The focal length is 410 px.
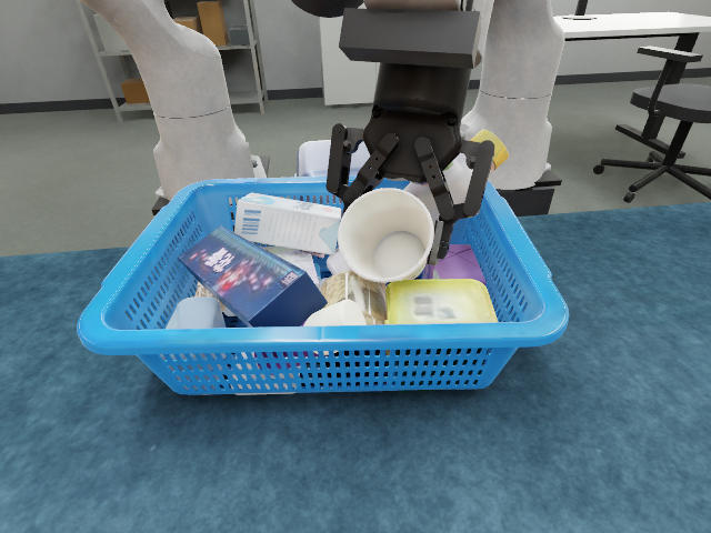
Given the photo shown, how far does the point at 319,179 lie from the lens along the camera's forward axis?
1.567 ft

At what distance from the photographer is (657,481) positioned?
29.9 centimetres

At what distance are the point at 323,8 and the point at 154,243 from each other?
0.272m

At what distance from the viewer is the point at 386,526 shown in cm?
27.9

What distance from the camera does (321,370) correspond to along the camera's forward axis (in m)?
0.327

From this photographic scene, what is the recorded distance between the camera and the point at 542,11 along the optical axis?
0.542 m

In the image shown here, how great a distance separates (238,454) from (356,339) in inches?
5.72

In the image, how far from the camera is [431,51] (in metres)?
0.264

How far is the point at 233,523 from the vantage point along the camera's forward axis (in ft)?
0.927

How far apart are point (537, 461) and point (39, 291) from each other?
0.561m

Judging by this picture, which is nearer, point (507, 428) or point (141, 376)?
point (507, 428)

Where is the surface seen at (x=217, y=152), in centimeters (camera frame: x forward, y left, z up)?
(61.5, 20.6, 17.0)

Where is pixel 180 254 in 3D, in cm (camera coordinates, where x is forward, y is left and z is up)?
(41.8, 17.7, 1.2)

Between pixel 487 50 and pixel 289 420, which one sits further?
pixel 487 50

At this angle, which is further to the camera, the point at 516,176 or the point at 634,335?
the point at 516,176

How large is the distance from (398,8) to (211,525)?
0.369 meters

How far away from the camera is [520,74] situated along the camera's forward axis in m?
0.595

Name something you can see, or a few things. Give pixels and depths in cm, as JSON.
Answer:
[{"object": "blue basket", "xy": [120, 291], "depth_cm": 32.0}, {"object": "milk carton", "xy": [293, 220], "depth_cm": 42.4}, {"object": "paper cup", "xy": [398, 240], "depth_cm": 41.0}, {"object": "dark blue box", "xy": [277, 288], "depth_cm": 30.2}]
